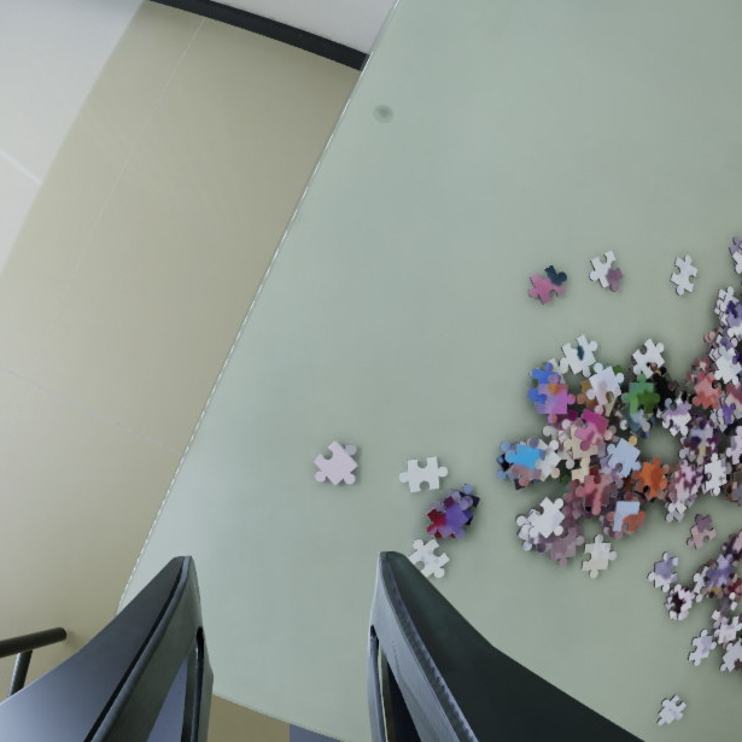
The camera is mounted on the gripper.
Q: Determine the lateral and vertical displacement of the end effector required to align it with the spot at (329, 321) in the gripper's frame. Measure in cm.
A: 2.7 centimeters right, 4.6 centimeters down
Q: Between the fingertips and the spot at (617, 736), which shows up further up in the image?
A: The fingertips
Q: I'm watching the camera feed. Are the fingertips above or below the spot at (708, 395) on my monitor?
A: Below
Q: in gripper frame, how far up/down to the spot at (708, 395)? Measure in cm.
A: 8.0 centimeters down
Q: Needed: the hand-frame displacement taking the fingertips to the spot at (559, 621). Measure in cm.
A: 17.3 centimeters right, 21.3 centimeters down, 16.7 centimeters forward
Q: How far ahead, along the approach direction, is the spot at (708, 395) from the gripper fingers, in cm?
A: About 21.6 centimeters
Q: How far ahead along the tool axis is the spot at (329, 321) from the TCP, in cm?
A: About 25.0 centimeters
